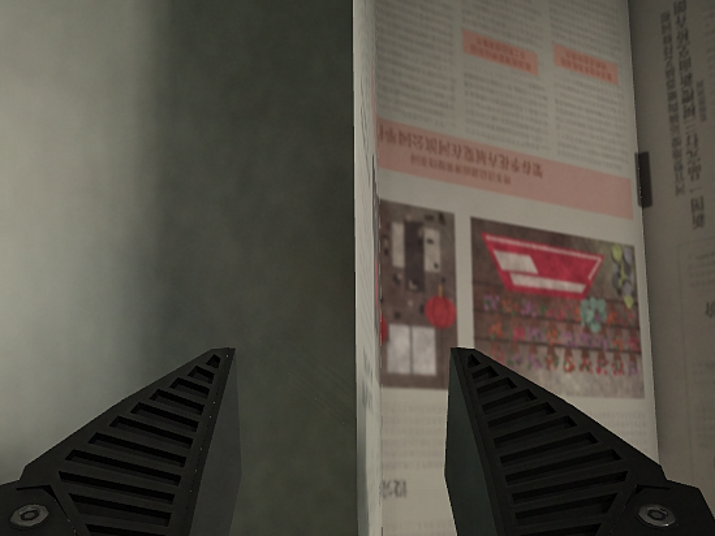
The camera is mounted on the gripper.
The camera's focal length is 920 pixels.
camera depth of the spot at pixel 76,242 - 11.7 in
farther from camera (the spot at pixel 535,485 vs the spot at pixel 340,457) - the spot at pixel 340,457
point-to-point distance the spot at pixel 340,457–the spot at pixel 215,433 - 8.2 in
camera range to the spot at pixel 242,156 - 13.3 in
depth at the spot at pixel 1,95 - 11.4 in
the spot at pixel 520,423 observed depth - 5.6 in
